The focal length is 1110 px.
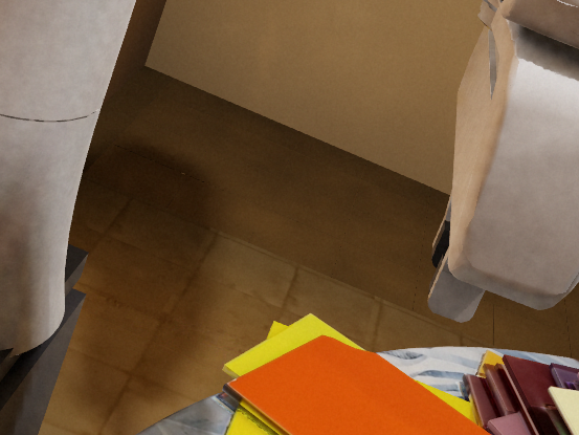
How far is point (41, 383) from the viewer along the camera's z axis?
0.697m

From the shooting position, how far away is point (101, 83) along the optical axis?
57.8 cm

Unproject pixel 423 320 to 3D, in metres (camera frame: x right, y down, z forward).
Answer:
(0.281, 0.215, 2.321)

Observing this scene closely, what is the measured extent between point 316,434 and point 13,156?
0.238m

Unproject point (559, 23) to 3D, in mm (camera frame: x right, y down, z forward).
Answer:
(75, -54, 306)

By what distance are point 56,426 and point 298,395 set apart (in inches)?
41.29

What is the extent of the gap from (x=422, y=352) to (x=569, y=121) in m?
0.514

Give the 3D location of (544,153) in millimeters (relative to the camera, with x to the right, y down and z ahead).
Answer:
(72, -18, 312)

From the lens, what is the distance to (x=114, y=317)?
1939 millimetres

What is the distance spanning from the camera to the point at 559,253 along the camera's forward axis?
319 millimetres

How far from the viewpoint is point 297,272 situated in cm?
230.6

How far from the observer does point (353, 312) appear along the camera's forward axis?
2.243 m

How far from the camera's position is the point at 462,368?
808 mm

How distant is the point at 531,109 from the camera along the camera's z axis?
0.310 meters

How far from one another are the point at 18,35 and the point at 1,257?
0.125 meters

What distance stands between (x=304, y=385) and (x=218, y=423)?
0.066 metres

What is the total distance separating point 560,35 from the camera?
1.013 ft
